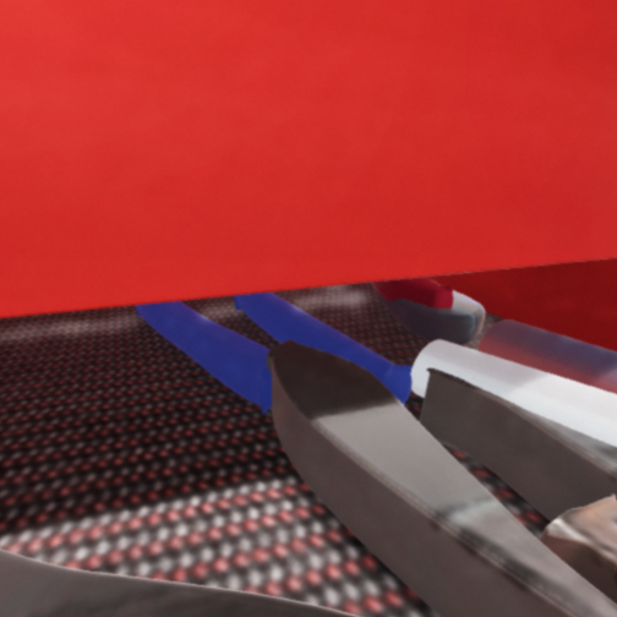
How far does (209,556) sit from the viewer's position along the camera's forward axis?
55mm

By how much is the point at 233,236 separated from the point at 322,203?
1.1 centimetres

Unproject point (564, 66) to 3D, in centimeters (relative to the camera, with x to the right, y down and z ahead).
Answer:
(2.8, -2.5, 6.1)

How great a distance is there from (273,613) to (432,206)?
0.050 meters

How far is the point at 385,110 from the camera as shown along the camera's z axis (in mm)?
52

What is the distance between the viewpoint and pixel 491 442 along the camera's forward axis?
0.267 feet

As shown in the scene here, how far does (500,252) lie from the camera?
0.065 meters

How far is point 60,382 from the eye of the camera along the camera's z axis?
0.353ft

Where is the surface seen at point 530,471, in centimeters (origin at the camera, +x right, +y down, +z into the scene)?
(3.7, 3.0, 7.3)

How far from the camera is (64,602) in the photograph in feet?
0.107

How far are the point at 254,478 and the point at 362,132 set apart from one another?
0.059 meters

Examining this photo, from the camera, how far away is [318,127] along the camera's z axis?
49mm

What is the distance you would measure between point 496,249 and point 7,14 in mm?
59

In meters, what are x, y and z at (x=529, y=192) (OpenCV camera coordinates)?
(0.027, -0.013, 0.064)

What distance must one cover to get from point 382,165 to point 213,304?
14.6cm

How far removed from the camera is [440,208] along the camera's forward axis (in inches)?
2.30

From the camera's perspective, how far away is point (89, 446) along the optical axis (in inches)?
3.14

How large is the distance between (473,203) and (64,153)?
48 mm
